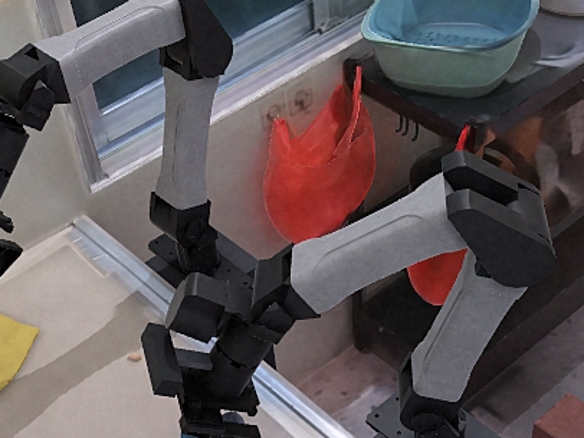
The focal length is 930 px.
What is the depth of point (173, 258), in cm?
148.3
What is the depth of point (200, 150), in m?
1.311
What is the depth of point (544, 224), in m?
0.892
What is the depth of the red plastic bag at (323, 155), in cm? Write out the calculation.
Physical size ≈ 21.6 cm
Opposite edges: (266, 168), (374, 145)
Apparent size = √((374 − 266)² + (168 − 145)²) = 110 px
Distance from the camera = focal length × physical size / apparent size = 930 × 21.6 / 110 = 182.6 cm
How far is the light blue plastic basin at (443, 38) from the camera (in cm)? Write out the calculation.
Physical size ≈ 29.7 cm
Opposite edges: (361, 28), (529, 28)
Apparent size = 529 − 361 = 168 px
Distance from the camera = focal length × physical size / apparent size = 930 × 29.7 / 168 = 164.4 cm
